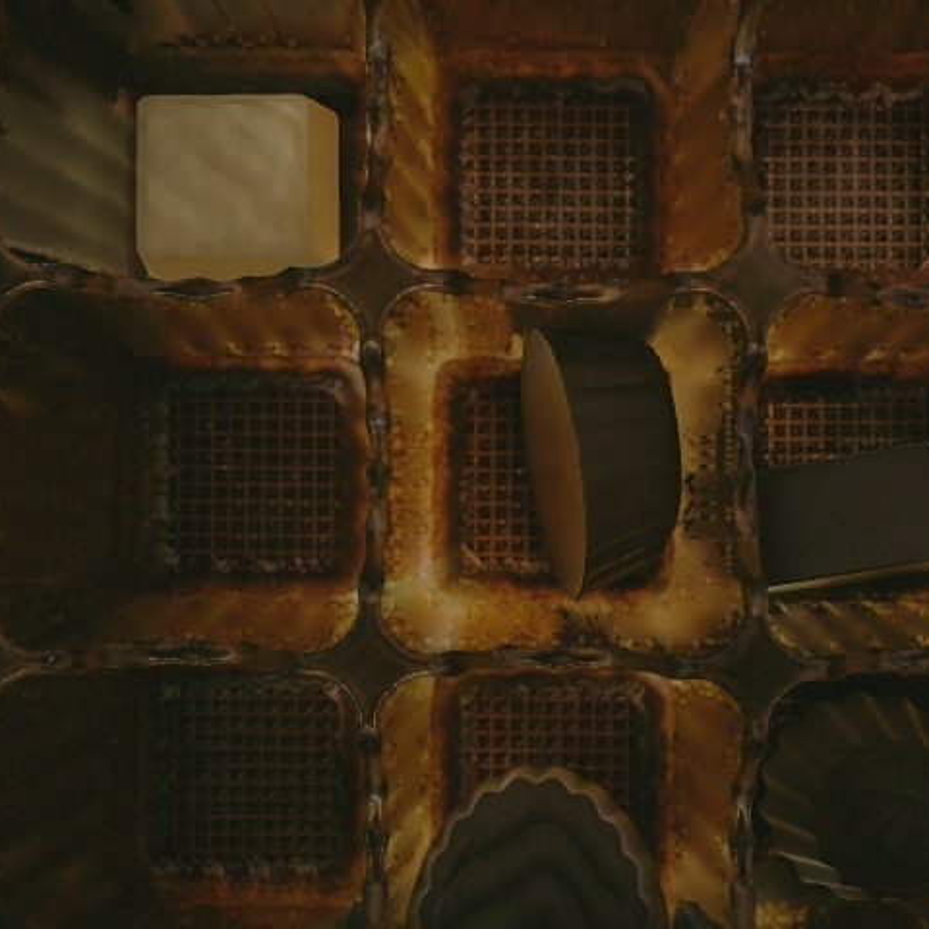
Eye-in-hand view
The lateral correction needed for the dark rectangular chocolate @ (866, 531) is to the right.
Measured along the approach axis, the fingertips are short of the dark round chocolate @ (862, 831) by 42 mm.
The off-center distance of the dark round chocolate @ (862, 831) from the gripper centerline is 43 mm to the right.
In the gripper's frame, the dark rectangular chocolate @ (866, 531) sits relative to its pointing line, up or down, at 5 mm up.
The along-axis distance from the fingertips to the dark rectangular chocolate @ (866, 531) works out to 54 mm.
